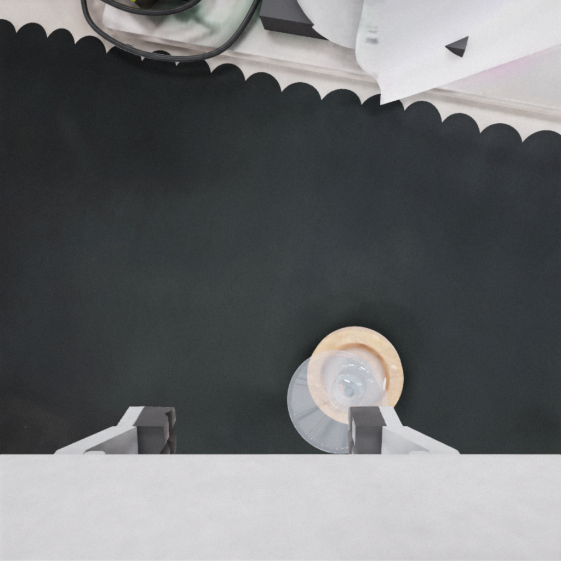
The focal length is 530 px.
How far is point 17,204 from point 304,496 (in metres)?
0.505

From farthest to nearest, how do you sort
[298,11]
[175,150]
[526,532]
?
[175,150] → [298,11] → [526,532]

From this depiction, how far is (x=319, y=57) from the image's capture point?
46.1cm

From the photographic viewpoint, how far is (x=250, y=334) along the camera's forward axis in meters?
0.482

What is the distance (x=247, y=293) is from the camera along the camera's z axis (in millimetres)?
483

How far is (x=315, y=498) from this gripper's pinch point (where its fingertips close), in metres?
0.073

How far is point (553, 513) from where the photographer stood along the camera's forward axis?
4.12 inches

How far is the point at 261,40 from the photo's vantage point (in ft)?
1.542

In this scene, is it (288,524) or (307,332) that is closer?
(288,524)

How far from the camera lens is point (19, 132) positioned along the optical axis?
0.524 m

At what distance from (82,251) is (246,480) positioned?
1.450 ft

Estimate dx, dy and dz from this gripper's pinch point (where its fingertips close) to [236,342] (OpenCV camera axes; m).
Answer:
(-0.034, 0.008, 0.303)

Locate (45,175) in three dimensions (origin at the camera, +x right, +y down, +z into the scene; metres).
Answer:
(-0.230, -0.103, 0.518)

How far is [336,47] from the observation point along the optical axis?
459 mm

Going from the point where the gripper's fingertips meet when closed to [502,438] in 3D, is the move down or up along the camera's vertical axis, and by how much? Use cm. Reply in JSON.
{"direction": "down", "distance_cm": 8.3}

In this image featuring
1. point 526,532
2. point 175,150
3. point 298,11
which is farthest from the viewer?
point 175,150

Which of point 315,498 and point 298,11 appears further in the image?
point 298,11

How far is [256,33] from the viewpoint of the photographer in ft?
1.545

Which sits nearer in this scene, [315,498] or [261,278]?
[315,498]

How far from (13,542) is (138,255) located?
1.376ft

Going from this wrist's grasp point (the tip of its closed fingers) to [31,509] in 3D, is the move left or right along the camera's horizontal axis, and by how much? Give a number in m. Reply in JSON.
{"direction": "left", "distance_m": 0.043}

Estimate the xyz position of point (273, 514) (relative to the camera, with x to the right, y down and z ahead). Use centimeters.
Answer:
(-0.1, 4.6, 10.5)

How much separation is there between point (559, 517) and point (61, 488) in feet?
0.333

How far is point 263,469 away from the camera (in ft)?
0.392

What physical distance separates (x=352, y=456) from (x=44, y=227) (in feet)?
1.550

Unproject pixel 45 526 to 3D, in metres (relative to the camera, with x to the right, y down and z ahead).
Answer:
(-0.045, 0.047, 0.101)

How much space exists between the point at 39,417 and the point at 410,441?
0.464 metres
